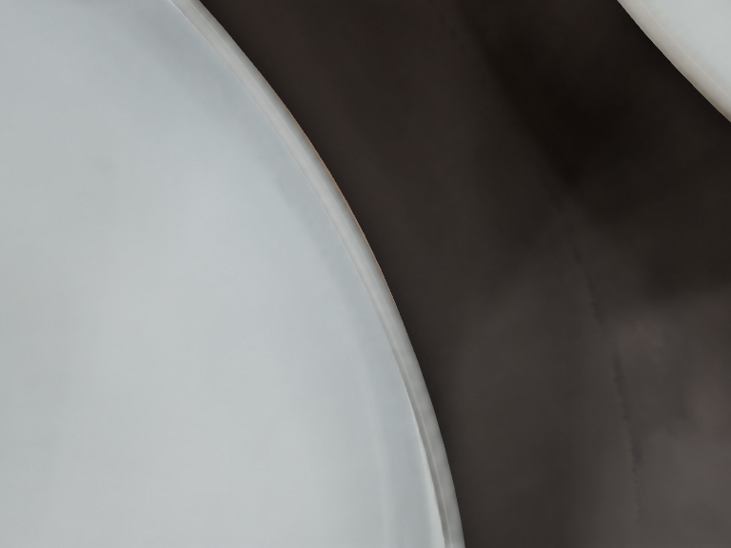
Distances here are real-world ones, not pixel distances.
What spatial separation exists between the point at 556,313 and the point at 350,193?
27mm

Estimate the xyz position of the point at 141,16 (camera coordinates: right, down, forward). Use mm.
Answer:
(-25, -28, 122)

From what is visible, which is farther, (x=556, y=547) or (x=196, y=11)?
(x=556, y=547)

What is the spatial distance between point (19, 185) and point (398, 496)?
0.192ft

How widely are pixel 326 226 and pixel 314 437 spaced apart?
2.6 centimetres

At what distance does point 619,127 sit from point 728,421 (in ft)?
0.111

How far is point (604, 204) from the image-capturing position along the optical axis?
118 millimetres

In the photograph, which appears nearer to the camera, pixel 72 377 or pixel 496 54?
pixel 496 54

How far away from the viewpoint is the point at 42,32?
12.7cm

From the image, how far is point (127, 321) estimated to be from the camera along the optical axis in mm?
134

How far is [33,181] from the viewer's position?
0.436 ft

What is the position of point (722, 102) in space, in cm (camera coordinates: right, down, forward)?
(2.6, -1.2, 8.1)

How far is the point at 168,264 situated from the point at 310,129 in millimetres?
23

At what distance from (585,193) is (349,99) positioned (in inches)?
1.10

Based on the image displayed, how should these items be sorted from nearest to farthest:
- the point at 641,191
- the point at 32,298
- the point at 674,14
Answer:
the point at 674,14 → the point at 641,191 → the point at 32,298

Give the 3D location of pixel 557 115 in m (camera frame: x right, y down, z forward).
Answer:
(0.020, -0.017, 0.117)

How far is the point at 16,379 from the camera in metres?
0.142

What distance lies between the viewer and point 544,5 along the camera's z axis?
114mm

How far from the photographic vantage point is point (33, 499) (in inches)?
5.77

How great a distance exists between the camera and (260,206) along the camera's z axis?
124 mm

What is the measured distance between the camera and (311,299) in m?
0.125

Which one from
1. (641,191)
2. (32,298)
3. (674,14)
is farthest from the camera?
(32,298)
